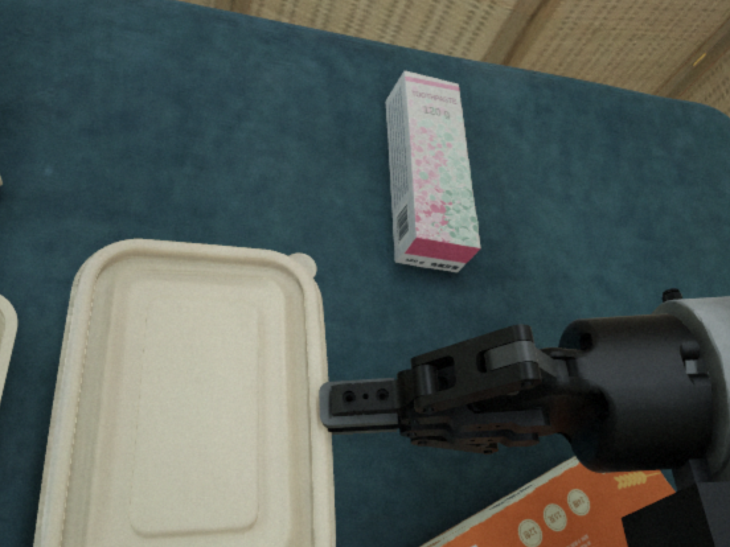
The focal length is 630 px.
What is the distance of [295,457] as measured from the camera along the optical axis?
0.298 m

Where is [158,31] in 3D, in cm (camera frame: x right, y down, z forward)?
(-19.4, -22.7, 58.9)

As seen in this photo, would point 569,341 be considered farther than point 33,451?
No

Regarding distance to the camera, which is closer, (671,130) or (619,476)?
(619,476)

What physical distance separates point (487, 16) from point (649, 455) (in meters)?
0.963

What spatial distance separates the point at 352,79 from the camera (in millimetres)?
639

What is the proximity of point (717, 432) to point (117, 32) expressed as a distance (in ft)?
1.841

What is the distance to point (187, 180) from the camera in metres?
0.518

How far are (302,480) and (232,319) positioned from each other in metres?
0.088

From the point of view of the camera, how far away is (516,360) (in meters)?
0.259

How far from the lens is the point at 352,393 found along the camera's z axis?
30.3 cm

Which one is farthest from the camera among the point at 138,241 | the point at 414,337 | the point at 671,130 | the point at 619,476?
the point at 671,130

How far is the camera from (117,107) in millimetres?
531

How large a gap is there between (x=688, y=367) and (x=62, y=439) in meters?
0.280

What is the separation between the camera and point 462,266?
1.800ft

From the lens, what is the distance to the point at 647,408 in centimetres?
27.6

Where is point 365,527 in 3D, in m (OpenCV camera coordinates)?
(0.000, 0.174, 0.426)
